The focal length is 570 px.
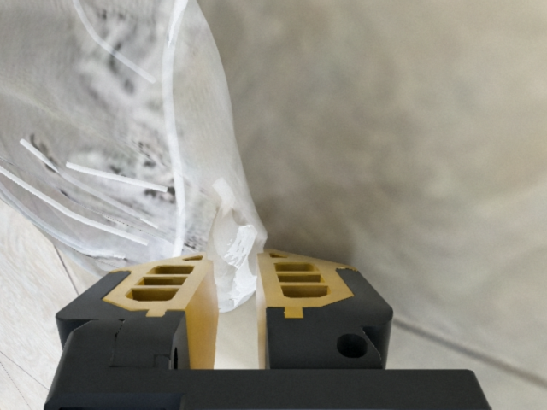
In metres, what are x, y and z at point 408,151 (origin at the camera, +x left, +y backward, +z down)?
(-0.029, -0.122, -0.011)

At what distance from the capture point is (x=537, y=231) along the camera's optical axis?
113mm

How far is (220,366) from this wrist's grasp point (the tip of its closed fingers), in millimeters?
86

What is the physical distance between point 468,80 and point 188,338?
0.247ft

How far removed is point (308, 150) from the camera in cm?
14.0

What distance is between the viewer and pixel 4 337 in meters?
0.52

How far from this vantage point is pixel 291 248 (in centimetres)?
16.7

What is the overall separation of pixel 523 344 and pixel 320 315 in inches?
2.07

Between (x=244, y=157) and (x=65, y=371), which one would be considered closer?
(x=65, y=371)

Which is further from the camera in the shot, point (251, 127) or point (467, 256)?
point (251, 127)

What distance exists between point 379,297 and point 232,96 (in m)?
0.06

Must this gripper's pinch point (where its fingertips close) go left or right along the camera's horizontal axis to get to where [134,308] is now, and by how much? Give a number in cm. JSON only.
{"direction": "left", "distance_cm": 1.7}

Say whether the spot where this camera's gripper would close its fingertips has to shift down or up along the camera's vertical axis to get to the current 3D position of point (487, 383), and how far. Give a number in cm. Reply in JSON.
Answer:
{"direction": "down", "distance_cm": 2.5}

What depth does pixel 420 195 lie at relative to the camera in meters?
0.13

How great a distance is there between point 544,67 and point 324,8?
1.70 inches

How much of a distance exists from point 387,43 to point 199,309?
0.238 ft

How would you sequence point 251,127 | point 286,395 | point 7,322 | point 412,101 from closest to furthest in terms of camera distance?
point 286,395 → point 412,101 → point 251,127 → point 7,322

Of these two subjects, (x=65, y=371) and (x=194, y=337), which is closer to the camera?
(x=65, y=371)

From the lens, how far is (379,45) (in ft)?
0.37

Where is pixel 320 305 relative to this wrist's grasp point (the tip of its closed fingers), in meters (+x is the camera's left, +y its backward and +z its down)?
(-0.020, 0.062, 0.000)

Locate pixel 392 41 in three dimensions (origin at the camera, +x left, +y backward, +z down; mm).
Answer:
(-23, -109, -31)

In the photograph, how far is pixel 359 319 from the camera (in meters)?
0.11

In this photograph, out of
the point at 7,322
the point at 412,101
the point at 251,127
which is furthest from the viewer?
the point at 7,322

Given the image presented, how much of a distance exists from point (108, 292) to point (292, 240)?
0.06m

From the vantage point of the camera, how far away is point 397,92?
11.5 cm

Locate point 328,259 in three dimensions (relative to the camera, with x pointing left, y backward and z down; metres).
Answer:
(-0.015, -0.159, 0.015)

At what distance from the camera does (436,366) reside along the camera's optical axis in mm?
155
